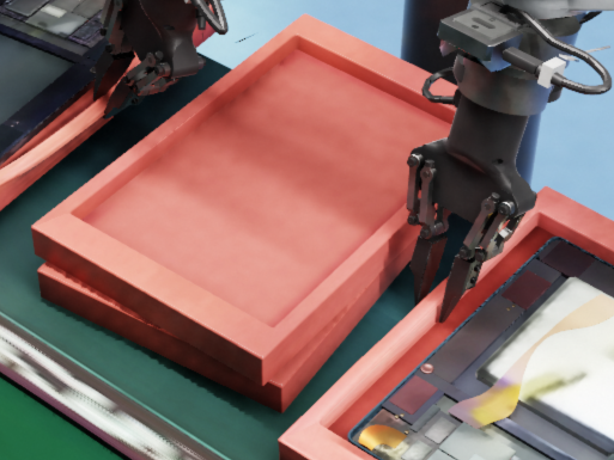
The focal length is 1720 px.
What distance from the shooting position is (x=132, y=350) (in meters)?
1.24

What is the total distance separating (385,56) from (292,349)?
1.022ft

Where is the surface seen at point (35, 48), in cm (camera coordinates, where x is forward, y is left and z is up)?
(145.5, 22.5, 15.1)

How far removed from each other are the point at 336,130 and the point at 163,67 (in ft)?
0.51

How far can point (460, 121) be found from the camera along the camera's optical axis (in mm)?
1165

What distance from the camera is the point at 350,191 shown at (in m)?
1.30

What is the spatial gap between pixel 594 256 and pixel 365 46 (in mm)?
266

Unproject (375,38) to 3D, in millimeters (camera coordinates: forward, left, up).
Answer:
(2714, -107, 300)

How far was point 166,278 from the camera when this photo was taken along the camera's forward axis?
1214mm

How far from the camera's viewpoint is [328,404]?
1171 mm

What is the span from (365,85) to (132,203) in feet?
0.74

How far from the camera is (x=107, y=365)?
4.046 feet

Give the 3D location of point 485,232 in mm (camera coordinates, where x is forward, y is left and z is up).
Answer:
(1209, -125, -2)

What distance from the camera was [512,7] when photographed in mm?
1101

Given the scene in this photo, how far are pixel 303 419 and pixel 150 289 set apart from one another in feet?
0.47

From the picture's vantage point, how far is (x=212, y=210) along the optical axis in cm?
128.7

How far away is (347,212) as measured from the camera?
1288 millimetres
